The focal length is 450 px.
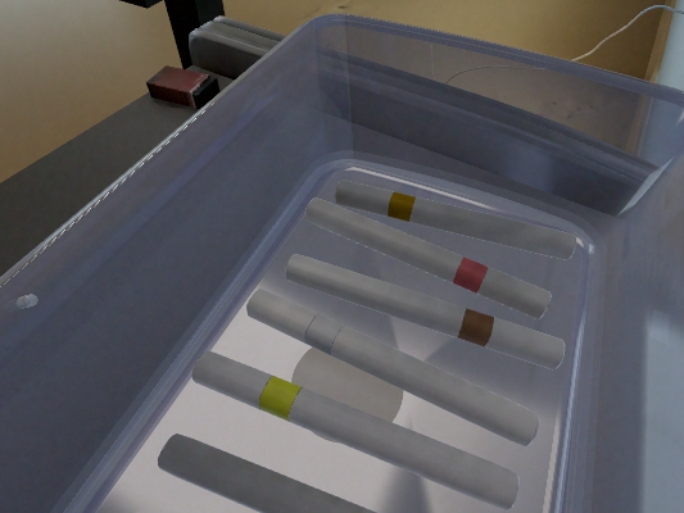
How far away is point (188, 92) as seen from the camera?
32.1 cm

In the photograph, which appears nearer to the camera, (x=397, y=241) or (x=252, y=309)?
(x=252, y=309)

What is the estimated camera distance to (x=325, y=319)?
0.616 feet

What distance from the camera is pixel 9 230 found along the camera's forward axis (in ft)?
0.835

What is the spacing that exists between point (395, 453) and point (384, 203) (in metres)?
0.124

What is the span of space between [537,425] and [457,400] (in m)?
0.029

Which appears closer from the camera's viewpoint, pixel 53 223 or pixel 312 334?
pixel 312 334

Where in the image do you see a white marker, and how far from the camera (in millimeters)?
(534, 307), 195 millimeters

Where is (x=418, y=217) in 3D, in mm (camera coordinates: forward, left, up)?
(232, -40, 20)

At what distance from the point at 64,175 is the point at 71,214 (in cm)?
3.7

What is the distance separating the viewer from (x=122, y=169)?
287mm

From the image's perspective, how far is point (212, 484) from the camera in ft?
0.489

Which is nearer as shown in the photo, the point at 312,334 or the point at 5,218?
the point at 312,334

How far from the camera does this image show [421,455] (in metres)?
0.153

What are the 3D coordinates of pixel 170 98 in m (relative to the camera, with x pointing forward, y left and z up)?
(0.331, 0.123, 0.114)

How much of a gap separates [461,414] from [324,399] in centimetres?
5.2

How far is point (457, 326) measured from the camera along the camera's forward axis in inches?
7.38

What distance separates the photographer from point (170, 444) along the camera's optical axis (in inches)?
6.14
